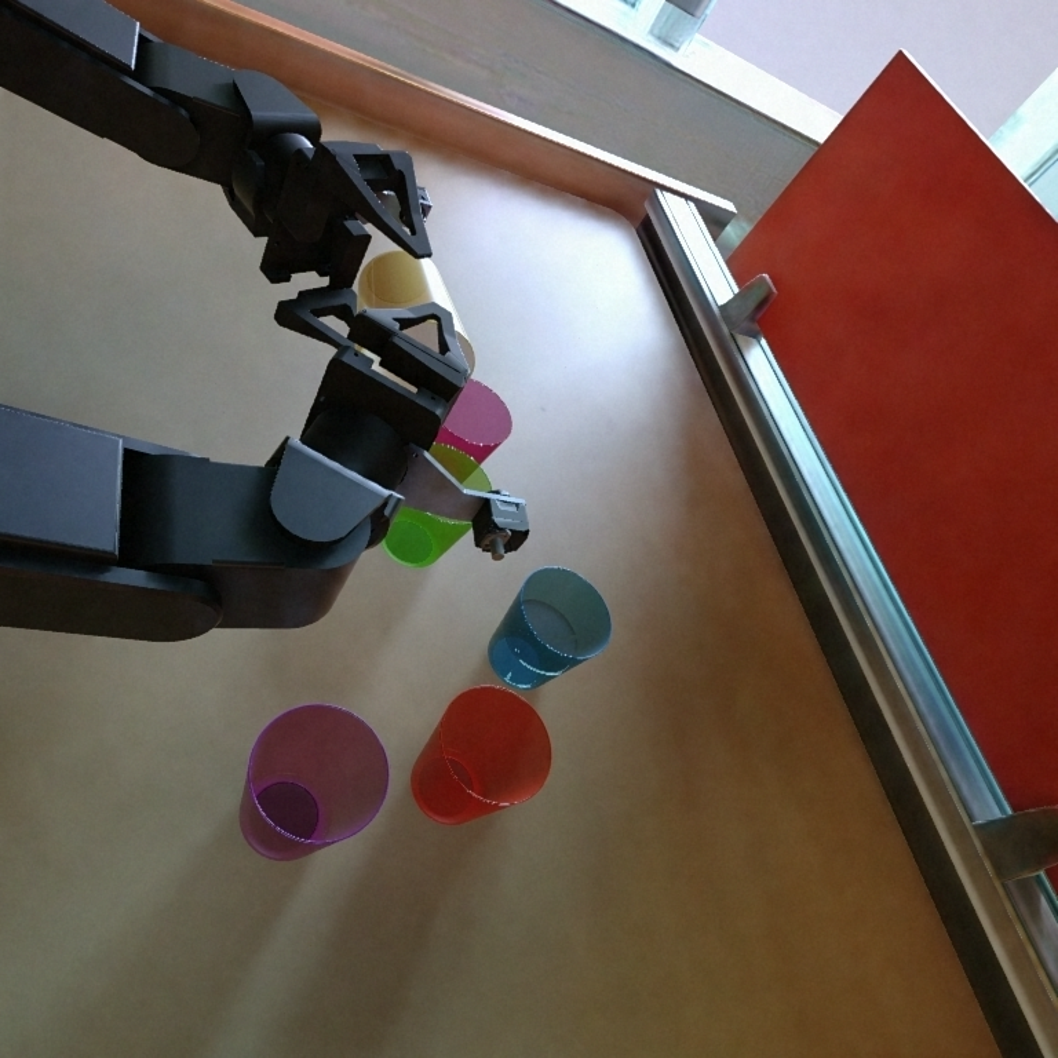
(1) Estimate the red plastic cup @ (502, 741)'s real width, not how big it looks in the image. Tell me briefly.
Solution: 0.076 meters, roughly.
(2) 0.06 meters of clearance, enough for the purple plastic cup @ (291, 781)?
Solution: no
(3) Can I get the width of the blue plastic cup @ (544, 648)? Tell me briefly.
Solution: That'd be about 0.101 meters.
